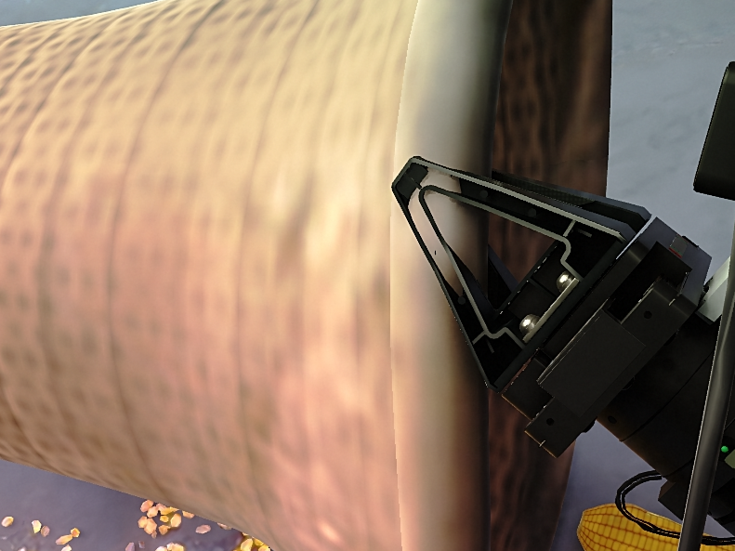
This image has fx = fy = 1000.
The distance between the lens and the point at (161,46) is 19.9 inches.
Measured point to point, the point at (334,264) and the point at (123,110) are 6.0 inches apart.
Along the camera's viewing axis, the point at (95,120) is 19.5 inches out.
In the depth comparison of the point at (48,179) and the point at (477,390), the closer one is the point at (477,390).
Between the point at (161,46) and the point at (95,120), the distance is 2.0 inches.
The depth of the point at (334,264) is 16.2 inches.
